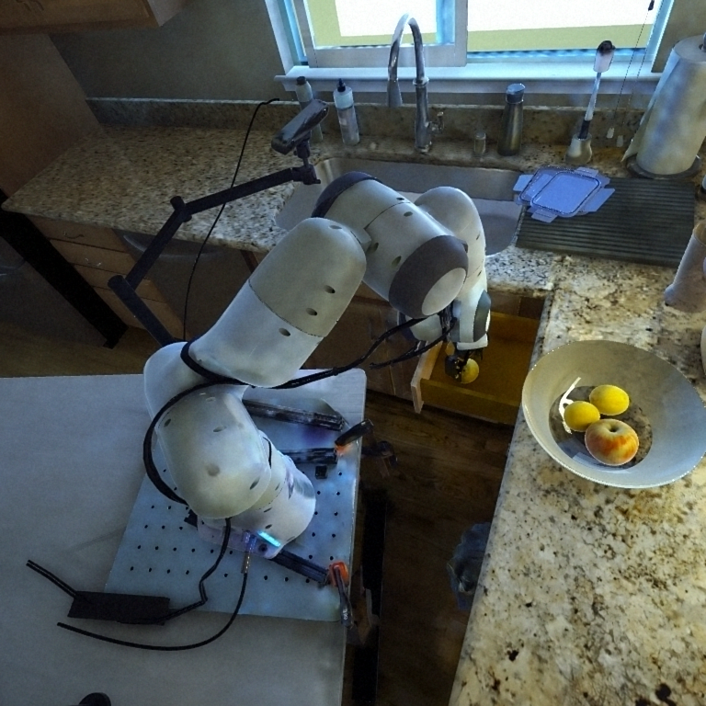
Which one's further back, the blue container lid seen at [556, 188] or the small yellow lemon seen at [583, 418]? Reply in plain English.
the blue container lid
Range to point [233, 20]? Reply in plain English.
It's 151.5 cm away.
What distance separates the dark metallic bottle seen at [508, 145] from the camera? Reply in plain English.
About 139.5 cm from the camera.
